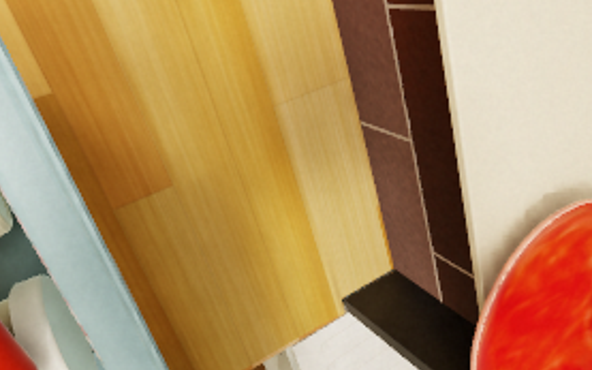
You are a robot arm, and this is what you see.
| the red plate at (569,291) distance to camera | 20.0 centimeters |
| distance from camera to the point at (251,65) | 26.6 centimeters |
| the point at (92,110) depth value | 24.3 centimeters |
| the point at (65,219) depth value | 12.2 centimeters |
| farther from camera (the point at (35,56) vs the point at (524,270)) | the point at (35,56) |
